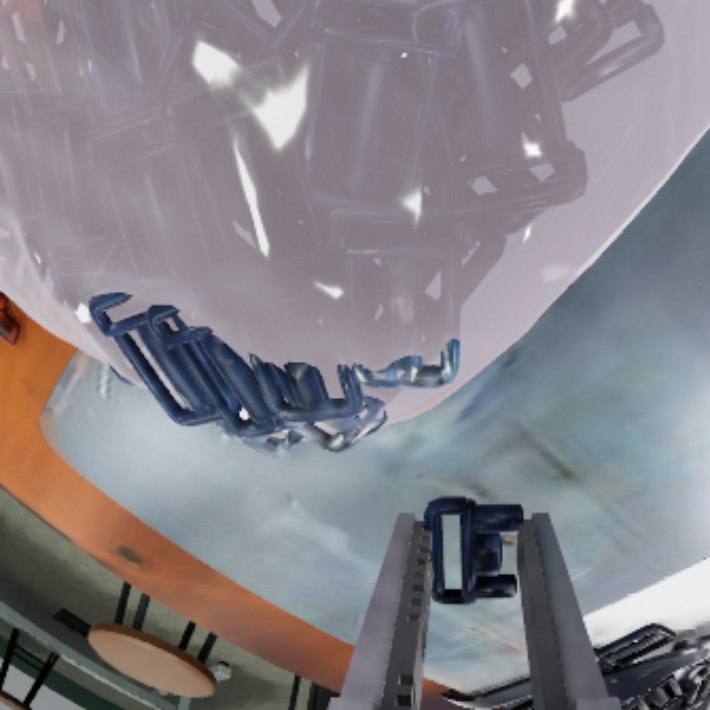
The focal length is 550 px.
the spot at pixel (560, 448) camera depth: 14.8 centimeters
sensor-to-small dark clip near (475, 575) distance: 10.9 centimeters
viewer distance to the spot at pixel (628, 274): 11.6 centimeters
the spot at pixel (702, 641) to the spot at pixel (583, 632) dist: 19.0 centimeters
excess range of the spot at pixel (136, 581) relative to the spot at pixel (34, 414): 5.8 centimeters
